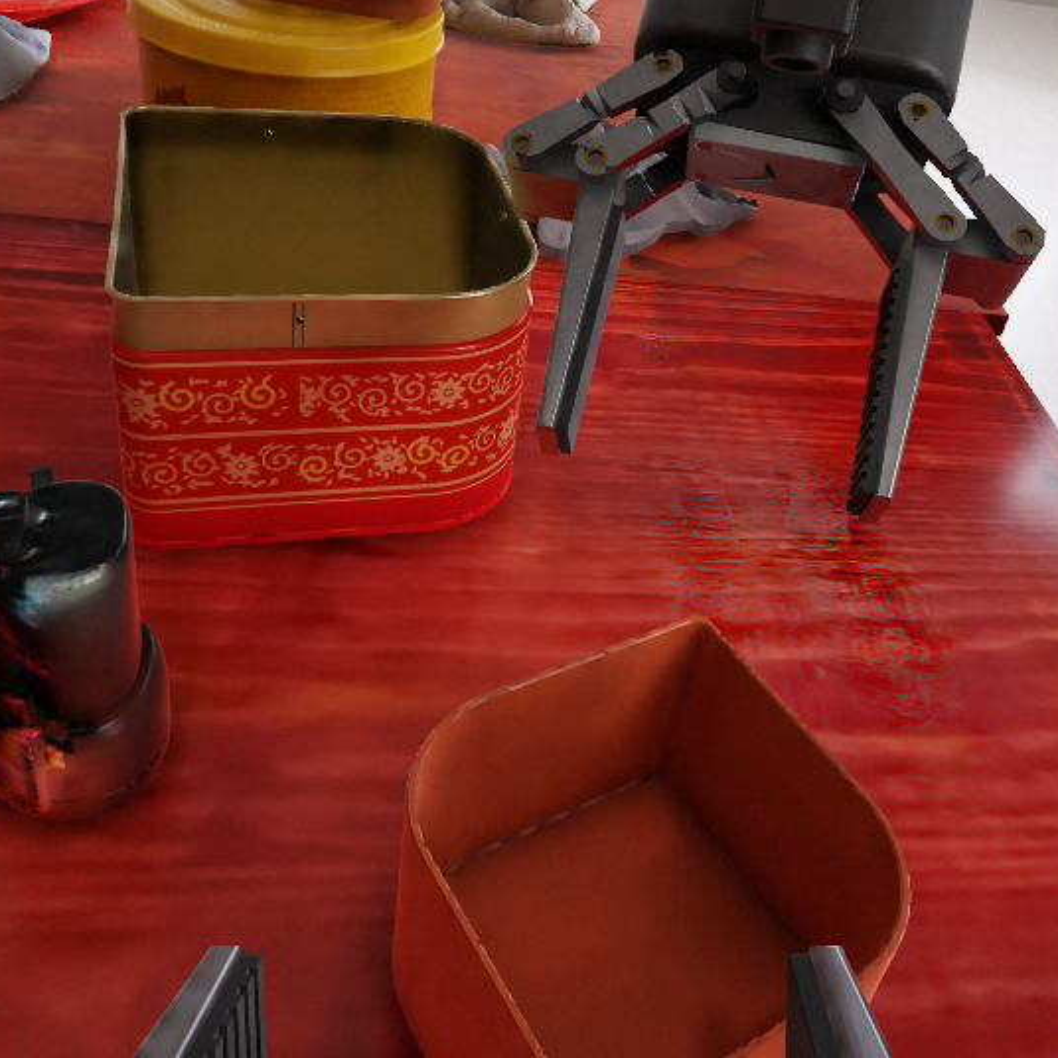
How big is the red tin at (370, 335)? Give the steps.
Physical span ≈ 12.3 cm
Endpoints: (110, 325), (526, 341)
Span in the image = sqrt((526 - 110)^2 + (341 - 325)^2) = 416 px
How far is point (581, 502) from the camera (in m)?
0.428
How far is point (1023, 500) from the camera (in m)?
0.472
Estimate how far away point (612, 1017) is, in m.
0.271
